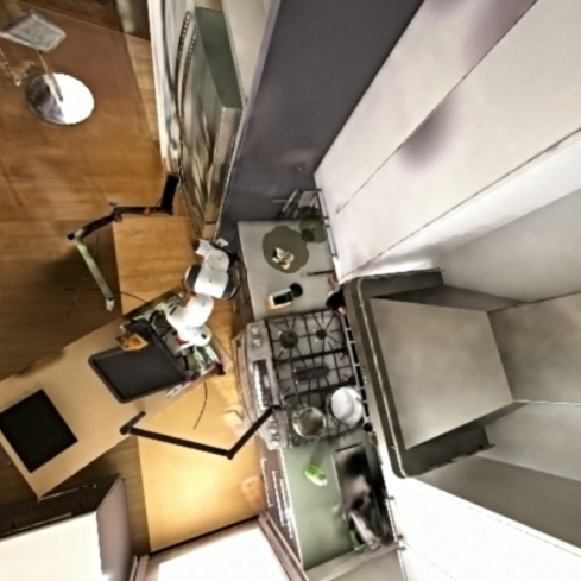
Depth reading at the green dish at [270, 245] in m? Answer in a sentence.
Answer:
The scene depth at the green dish at [270, 245] is 1.92 metres.
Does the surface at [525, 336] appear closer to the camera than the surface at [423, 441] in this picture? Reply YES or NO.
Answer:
YES
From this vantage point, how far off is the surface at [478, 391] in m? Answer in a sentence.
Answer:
By my estimate, the surface at [478, 391] is 0.97 metres from the camera.
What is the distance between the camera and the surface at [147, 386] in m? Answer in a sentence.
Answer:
Measured from the camera, the surface at [147, 386] is 1.55 metres away.
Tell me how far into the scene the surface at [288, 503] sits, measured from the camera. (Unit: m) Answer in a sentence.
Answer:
Along the camera's viewing axis, the surface at [288, 503] is 1.75 metres out.
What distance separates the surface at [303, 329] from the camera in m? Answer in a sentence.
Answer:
From the lens, the surface at [303, 329] is about 1.99 metres away.
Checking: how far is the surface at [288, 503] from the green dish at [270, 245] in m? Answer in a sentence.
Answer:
The real-world distance between the surface at [288, 503] and the green dish at [270, 245] is approximately 1.61 metres.
